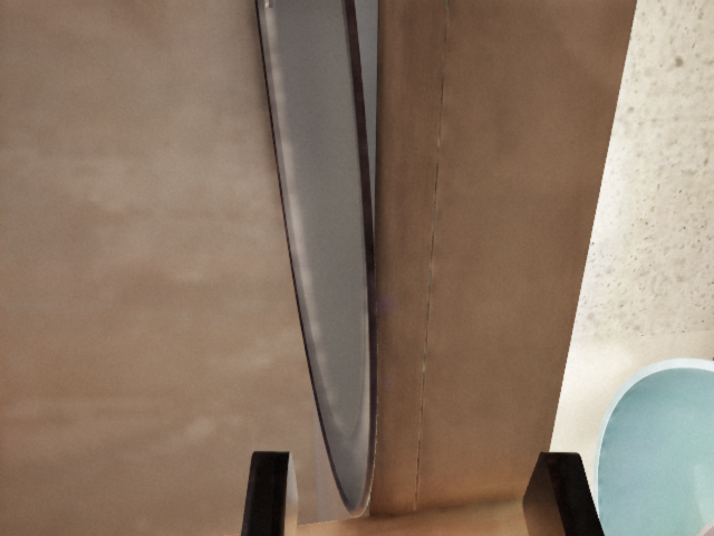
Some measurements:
> Would the plate @ (312,203) be farther from the viewpoint than the surface at (438,99)?
[1] No [2] Yes
2
> Which object has the greater depth, the surface at (482,147) or the surface at (466,446)?
[1] the surface at (482,147) [2] the surface at (466,446)
2
> Is the surface at (565,2) located more distant from the camera compared to the surface at (131,390)?
[1] No [2] Yes
1
> Give me the depth of the surface at (395,114).
[1] 571 millimetres [2] 1142 millimetres [3] 143 millimetres [4] 286 millimetres
3
> please estimate depth for the surface at (617,56)
[1] 146 millimetres [2] 306 millimetres
1
> How far is the surface at (565,2) to the plate @ (312,203)?
[1] 240 millimetres [2] 112 millimetres
2
